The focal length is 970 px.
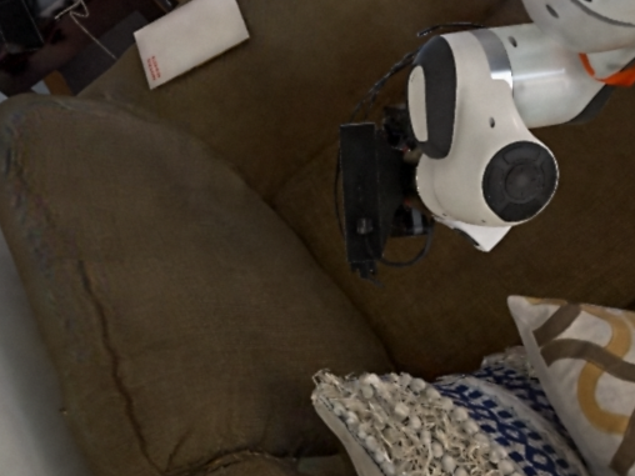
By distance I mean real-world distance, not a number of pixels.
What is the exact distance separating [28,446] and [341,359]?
17.97 inches

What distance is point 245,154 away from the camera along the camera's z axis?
1.634 m

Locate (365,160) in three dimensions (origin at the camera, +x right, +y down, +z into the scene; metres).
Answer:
(0.047, -0.078, 0.991)

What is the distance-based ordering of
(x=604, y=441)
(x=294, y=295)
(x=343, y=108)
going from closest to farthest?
1. (x=604, y=441)
2. (x=294, y=295)
3. (x=343, y=108)

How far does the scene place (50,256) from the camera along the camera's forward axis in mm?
1376

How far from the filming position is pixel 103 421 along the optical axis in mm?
1259

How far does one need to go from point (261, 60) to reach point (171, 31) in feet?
0.554

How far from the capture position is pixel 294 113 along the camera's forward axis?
1.663 meters

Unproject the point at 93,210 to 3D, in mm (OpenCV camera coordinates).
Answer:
(-327, -40, 1399)

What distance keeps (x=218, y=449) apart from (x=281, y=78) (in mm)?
664

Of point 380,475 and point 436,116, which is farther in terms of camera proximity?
point 380,475

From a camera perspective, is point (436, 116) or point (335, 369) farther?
point (335, 369)

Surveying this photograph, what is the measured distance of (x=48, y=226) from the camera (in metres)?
1.393

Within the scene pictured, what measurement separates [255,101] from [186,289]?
1.380ft

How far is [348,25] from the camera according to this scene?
63.43 inches

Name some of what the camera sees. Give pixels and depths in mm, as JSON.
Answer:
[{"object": "couch", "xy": [103, 256], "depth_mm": 1359}]

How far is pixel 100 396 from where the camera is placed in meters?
1.279

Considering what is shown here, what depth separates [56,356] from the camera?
4.350ft
